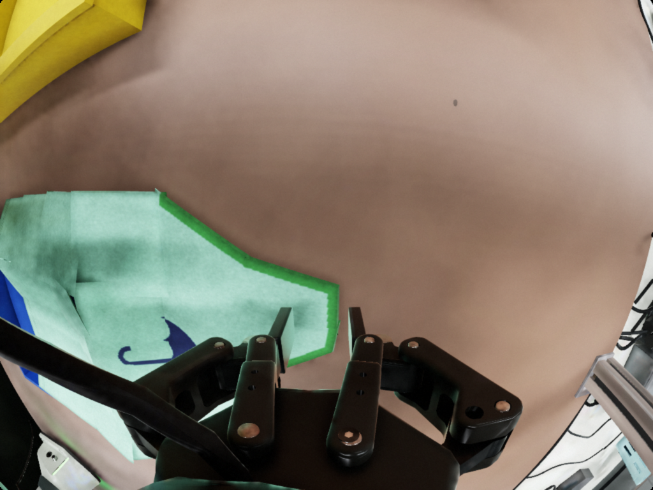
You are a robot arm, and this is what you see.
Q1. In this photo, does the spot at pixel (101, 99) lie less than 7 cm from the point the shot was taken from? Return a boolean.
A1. false

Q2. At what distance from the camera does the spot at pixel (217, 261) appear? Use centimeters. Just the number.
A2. 18.6

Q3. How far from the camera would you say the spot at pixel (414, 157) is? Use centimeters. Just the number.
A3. 16.6

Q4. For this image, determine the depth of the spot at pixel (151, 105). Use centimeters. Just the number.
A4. 16.2

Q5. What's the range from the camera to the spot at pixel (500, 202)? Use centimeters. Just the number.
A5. 17.0

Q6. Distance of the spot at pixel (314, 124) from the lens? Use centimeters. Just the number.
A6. 16.4

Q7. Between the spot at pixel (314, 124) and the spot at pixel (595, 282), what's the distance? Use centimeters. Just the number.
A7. 29.3

